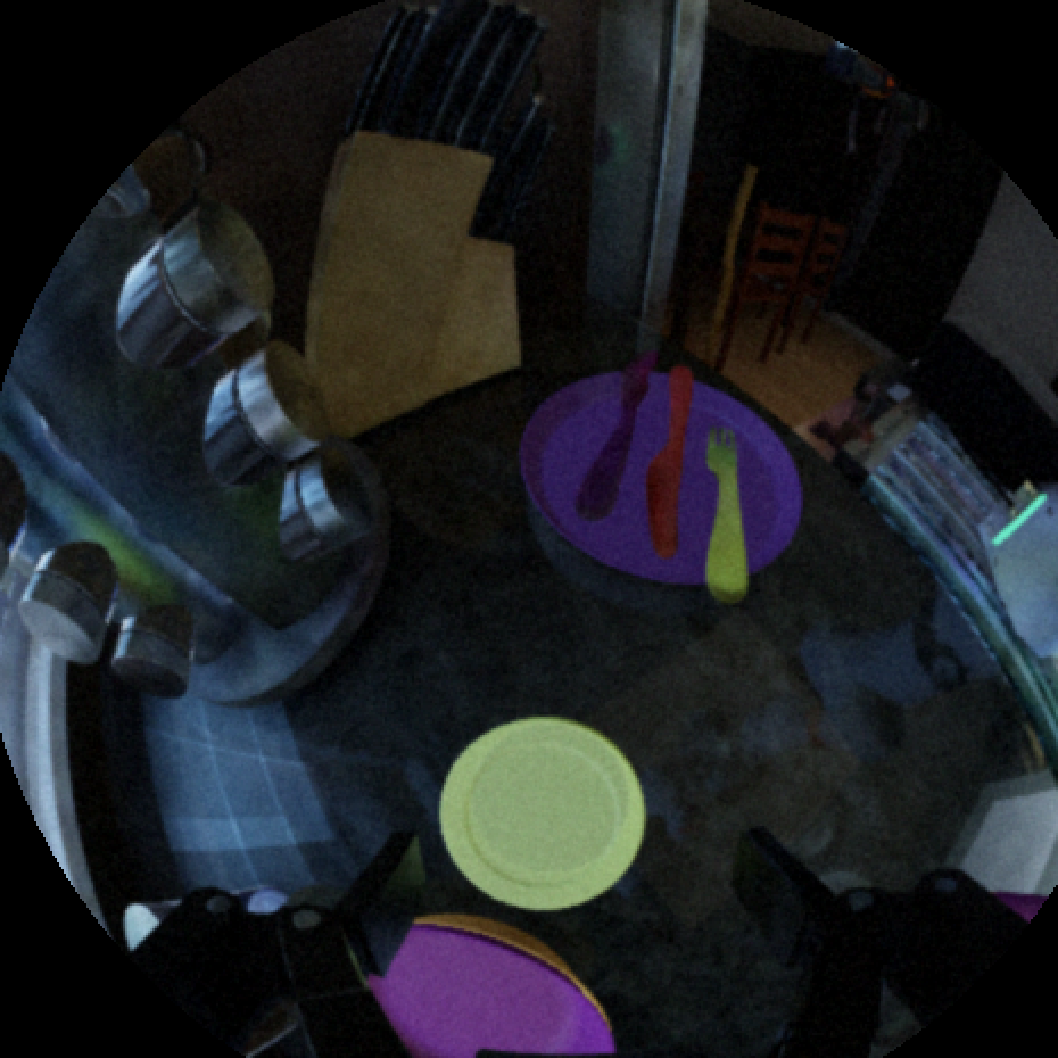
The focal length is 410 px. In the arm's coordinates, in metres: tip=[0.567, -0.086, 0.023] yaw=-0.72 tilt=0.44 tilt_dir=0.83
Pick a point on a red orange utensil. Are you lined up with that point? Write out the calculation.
Red orange utensil: pixel (681, 394)
Spot straight below the gripper: (572, 820)
Error right in the image: about 0.083 m
Error up in the image: about 0.267 m
Image right, in the arm's axes = (cos(yaw), sin(yaw)) = (cos(-0.72), sin(-0.72)) = (0.752, -0.659)
Image up, in the arm's axes = (-sin(yaw), cos(yaw)) = (0.659, 0.752)
Move = error right * image right + error up * image up = 0.083 * (0.752, -0.659) + 0.267 * (0.659, 0.752) = (0.238, 0.146) m
Goal = tip + move = (0.567, -0.086) + (0.238, 0.146) = (0.805, 0.060) m
Length of the move = sqrt(0.238^2 + 0.146^2) = 0.279 m
Lined up (within 0.02 m)? 0.279 >= 0.02, so no
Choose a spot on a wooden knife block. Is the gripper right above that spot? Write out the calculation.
Wooden knife block: pixel (390, 219)
Spot straight below the gripper: (572, 820)
Error right in the image: about -0.108 m
Error up in the image: about 0.278 m
Image right, in the arm's axes = (cos(yaw), sin(yaw)) = (cos(-0.72), sin(-0.72)) = (0.752, -0.659)
Image up, in the arm's axes = (-sin(yaw), cos(yaw)) = (0.659, 0.752)
Move = error right * image right + error up * image up = -0.108 * (0.752, -0.659) + 0.278 * (0.659, 0.752) = (0.102, 0.280) m
Goal = tip + move = (0.567, -0.086) + (0.102, 0.280) = (0.669, 0.194) m
Length of the move = sqrt(0.102^2 + 0.280^2) = 0.298 m
Lined up (within 0.02 m)? 0.298 >= 0.02, so no
